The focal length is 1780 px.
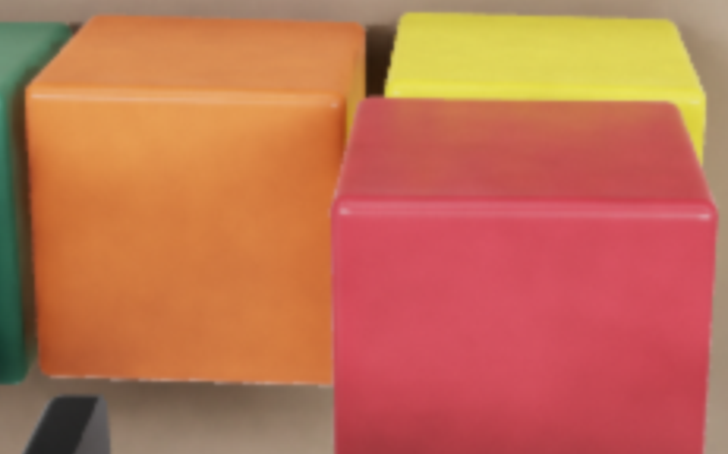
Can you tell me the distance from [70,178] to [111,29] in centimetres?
4.0

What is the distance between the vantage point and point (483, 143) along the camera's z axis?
248 millimetres

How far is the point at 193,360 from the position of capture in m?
0.290

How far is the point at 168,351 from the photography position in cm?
29.0

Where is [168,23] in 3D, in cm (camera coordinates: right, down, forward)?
(-3.4, -3.6, 31.5)

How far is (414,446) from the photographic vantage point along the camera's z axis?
0.778 ft

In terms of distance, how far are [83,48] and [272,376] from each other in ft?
0.206

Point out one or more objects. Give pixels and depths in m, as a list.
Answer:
- yellow block (549, 61): 0.285 m
- red block (480, 323): 0.230 m

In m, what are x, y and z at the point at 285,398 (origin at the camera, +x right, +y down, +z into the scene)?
(-0.015, 0.033, 0.347)

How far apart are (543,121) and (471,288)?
3.9cm

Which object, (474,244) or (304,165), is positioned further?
(304,165)

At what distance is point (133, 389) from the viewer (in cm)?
34.8

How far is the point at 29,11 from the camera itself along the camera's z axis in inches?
12.74

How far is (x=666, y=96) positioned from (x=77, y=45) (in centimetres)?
9.9

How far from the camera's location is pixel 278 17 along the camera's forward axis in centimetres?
32.1

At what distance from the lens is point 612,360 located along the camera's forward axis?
23.1cm
